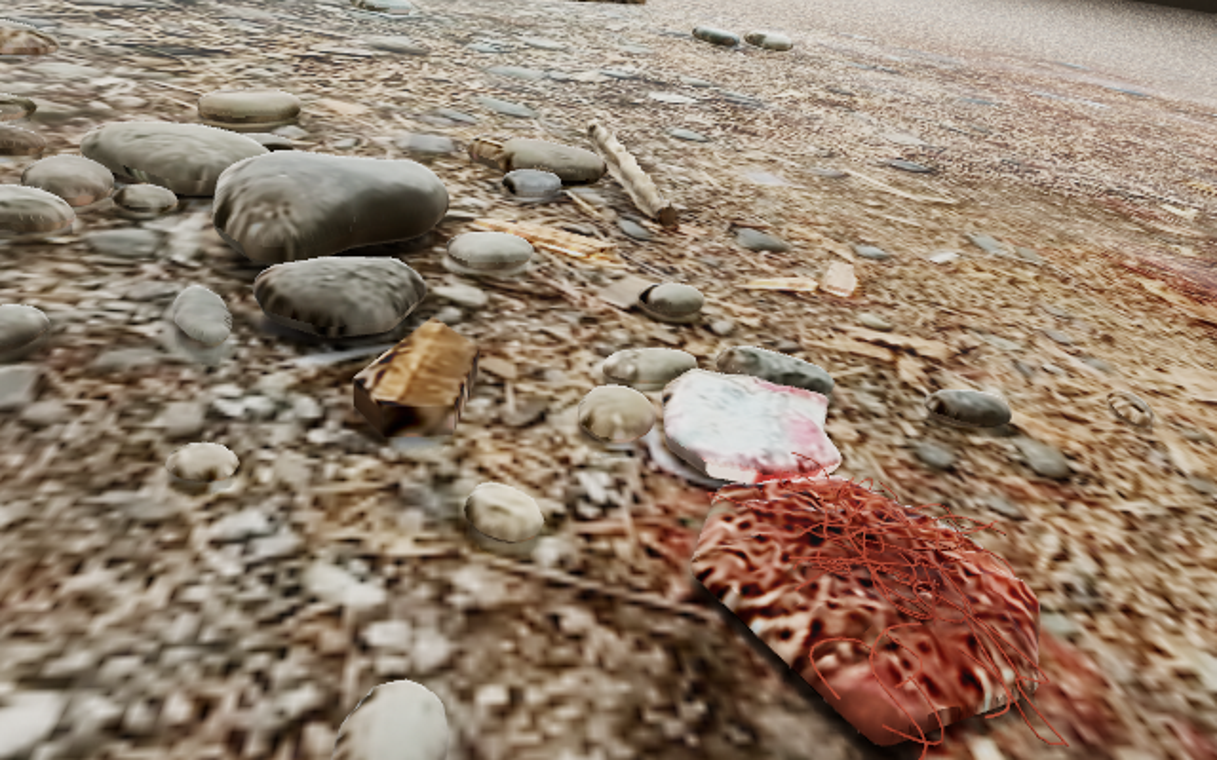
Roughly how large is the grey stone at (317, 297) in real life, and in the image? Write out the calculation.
Physical size ≈ 7.2 cm
Opposite edges: (254, 297), (424, 297)
Size in the image = 424 - 254 = 170 px
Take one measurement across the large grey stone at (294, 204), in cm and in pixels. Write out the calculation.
Physical size ≈ 12.0 cm
Opposite edges: (211, 218), (440, 180)
Size in the image = sqrt((440 - 211)^2 + (218 - 180)^2) = 232 px
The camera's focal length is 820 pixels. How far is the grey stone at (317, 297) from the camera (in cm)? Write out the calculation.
Depth = focal length * physical size / size in the image = 820 * 7.2 / 170 = 34.7 cm
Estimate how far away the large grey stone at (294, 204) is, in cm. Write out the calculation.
Depth = focal length * physical size / size in the image = 820 * 12.0 / 232 = 42.4 cm
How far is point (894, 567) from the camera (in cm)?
26.3
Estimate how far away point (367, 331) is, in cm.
35.6
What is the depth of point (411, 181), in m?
0.437
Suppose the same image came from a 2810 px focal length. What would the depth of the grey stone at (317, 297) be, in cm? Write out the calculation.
Depth = focal length * physical size / size in the image = 2810 * 7.2 / 170 = 119.0 cm
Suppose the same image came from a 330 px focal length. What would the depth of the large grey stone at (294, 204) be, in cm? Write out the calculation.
Depth = focal length * physical size / size in the image = 330 * 12.0 / 232 = 17.1 cm
